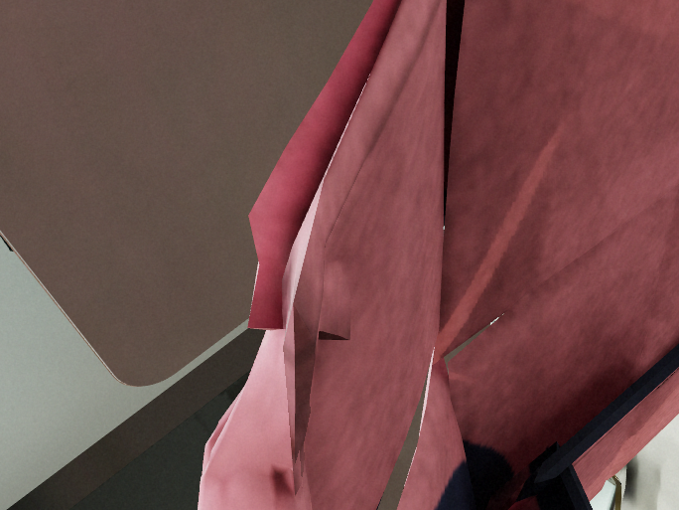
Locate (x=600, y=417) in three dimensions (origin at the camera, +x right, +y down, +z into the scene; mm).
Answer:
(60, 37, 194)

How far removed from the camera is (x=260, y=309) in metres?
0.076

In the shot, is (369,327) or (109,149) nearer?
(369,327)

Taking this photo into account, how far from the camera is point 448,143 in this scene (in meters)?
0.139

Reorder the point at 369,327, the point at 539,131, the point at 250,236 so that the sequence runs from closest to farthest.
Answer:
1. the point at 369,327
2. the point at 539,131
3. the point at 250,236

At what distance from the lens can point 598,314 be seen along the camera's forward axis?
20.6 centimetres

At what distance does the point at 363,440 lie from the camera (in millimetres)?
125

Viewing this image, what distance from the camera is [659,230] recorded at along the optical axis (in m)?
0.205

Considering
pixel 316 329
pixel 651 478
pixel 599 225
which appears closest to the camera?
pixel 316 329

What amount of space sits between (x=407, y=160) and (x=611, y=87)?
0.189 feet

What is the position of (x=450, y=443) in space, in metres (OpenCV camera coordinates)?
(0.023, 0.039, 0.175)

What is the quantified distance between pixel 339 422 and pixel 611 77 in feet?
0.244

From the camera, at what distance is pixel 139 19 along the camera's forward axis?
1.517ft

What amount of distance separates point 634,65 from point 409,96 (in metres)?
0.067

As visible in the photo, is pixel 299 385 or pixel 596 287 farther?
pixel 596 287

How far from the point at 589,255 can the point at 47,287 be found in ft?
1.315

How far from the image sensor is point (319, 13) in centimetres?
53.3

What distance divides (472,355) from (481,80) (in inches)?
2.73

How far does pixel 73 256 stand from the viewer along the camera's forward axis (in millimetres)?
514

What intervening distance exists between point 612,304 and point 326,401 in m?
0.124

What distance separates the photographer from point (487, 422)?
0.634 ft

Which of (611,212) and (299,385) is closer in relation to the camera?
(299,385)

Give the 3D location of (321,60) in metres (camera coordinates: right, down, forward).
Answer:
(-0.012, -0.126, 0.553)
